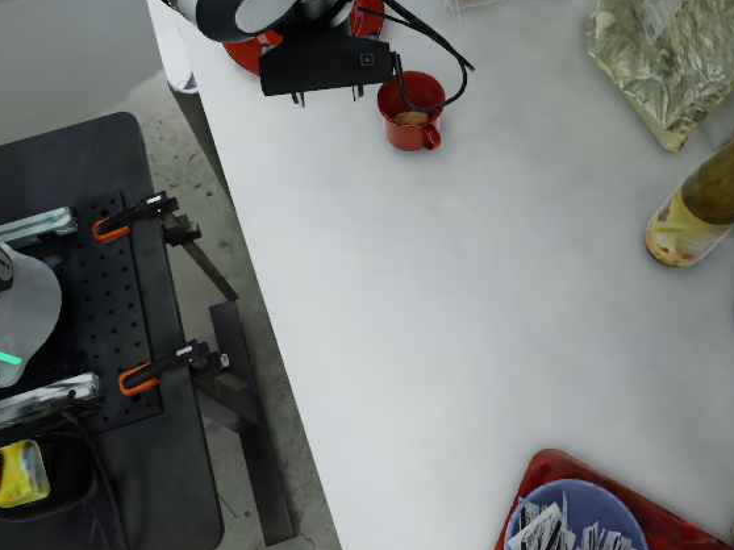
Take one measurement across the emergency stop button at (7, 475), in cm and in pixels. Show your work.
Actual size ≈ 6.1 cm
Edges: (7, 446), (7, 507)
Size in pixels = 507 − 446 = 61 px
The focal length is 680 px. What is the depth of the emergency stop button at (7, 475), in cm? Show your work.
Depth = focal length × actual size ÷ size in pixels = 680 × 6.1 ÷ 61 = 68.0 cm
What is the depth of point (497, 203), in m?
0.92
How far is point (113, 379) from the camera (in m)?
0.80
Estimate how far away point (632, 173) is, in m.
0.93
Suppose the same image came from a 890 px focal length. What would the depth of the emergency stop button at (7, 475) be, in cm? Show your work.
Depth = focal length × actual size ÷ size in pixels = 890 × 6.1 ÷ 61 = 89.0 cm
